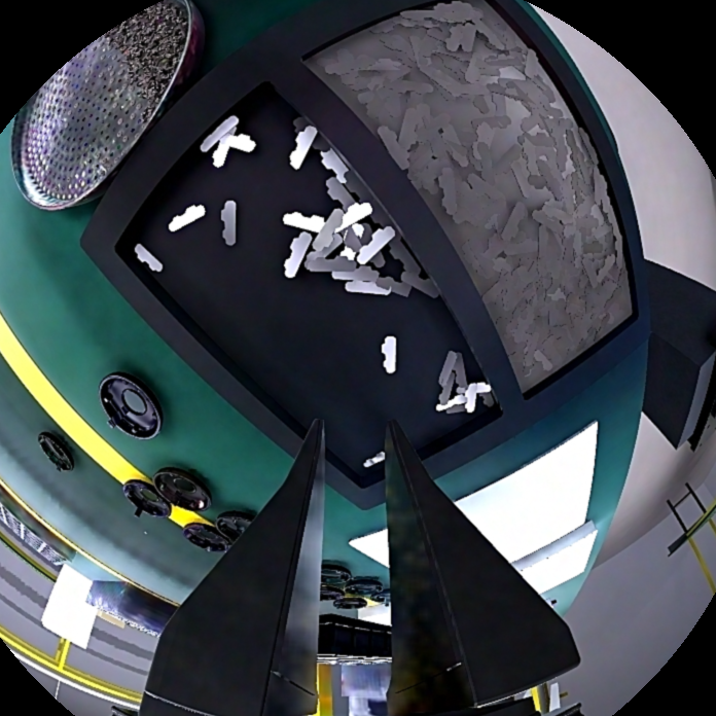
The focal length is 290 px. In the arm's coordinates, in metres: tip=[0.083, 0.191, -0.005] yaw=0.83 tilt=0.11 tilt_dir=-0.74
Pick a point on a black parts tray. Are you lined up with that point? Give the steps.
Black parts tray: pixel (240, 321)
Where the gripper would land: (352, 375)
Error right in the picture ≈ -0.044 m
Error up in the picture ≈ 0.025 m
Picture right, in the arm's axes = (cos(yaw), sin(yaw)) = (cos(0.83), sin(0.83)) = (0.675, 0.738)
Picture up, in the arm's axes = (-sin(yaw), cos(yaw)) = (-0.738, 0.675)
Move = error right · picture right + error up · picture up = -0.044 · (0.675, 0.738) + 0.025 · (-0.738, 0.675) = (-0.048, -0.016) m
Goal = tip + move = (0.083, 0.191) + (-0.048, -0.016) = (0.035, 0.175) m
Length of the move = √((-0.048)² + (-0.016)²) = 0.051 m
Lined up (within 0.02 m)? 0.051 ≥ 0.02, so no
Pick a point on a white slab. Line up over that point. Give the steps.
White slab: pixel (570, 558)
Where the gripper would land: (352, 375)
Error right in the picture ≈ 0.294 m
Error up in the picture ≈ -0.269 m
Picture right, in the arm's axes = (cos(yaw), sin(yaw)) = (cos(0.83), sin(0.83)) = (0.675, 0.738)
Picture up, in the arm's axes = (-sin(yaw), cos(yaw)) = (-0.738, 0.675)
Move = error right · picture right + error up · picture up = 0.294 · (0.675, 0.738) + (-0.269) · (-0.738, 0.675) = (0.397, 0.035) m
Goal = tip + move = (0.083, 0.191) + (0.397, 0.035) = (0.480, 0.226) m
Length of the move = √(0.397² + 0.035²) = 0.399 m
Already lined up (within 0.02 m)? 0.399 ≥ 0.02, so no
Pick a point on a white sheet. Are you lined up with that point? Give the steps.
White sheet: pixel (558, 496)
Where the gripper would land: (352, 375)
Error right in the picture ≈ 0.175 m
Error up in the picture ≈ -0.118 m
Picture right, in the arm's axes = (cos(yaw), sin(yaw)) = (cos(0.83), sin(0.83)) = (0.675, 0.738)
Picture up, in the arm's axes = (-sin(yaw), cos(yaw)) = (-0.738, 0.675)
Move = error right · picture right + error up · picture up = 0.175 · (0.675, 0.738) + (-0.118) · (-0.738, 0.675) = (0.205, 0.049) m
Goal = tip + move = (0.083, 0.191) + (0.205, 0.049) = (0.288, 0.240) m
Length of the move = √(0.205² + 0.049²) = 0.211 m
Lined up (within 0.02 m)? 0.211 ≥ 0.02, so no
